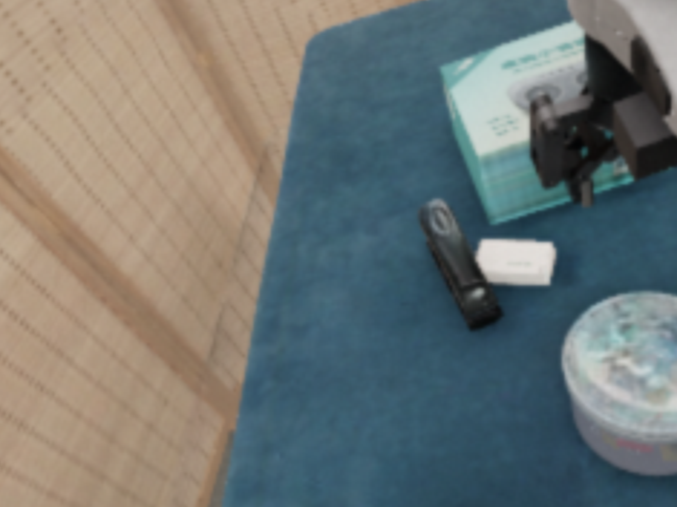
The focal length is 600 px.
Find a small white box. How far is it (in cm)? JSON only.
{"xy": [519, 257], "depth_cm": 51.5}
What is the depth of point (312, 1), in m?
1.226
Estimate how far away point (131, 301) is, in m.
1.103
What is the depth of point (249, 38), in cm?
123.0
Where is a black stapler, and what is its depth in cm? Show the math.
Position in the image: (450, 263)
Opposite edges: (427, 201), (489, 325)
Size in pixels = √((489 - 427)² + (325 - 201)²) = 139 px
True size ≈ 12.1 cm
Distance = focal length · true size / size in pixels = 600 · 12.1 / 139 = 52.2 cm
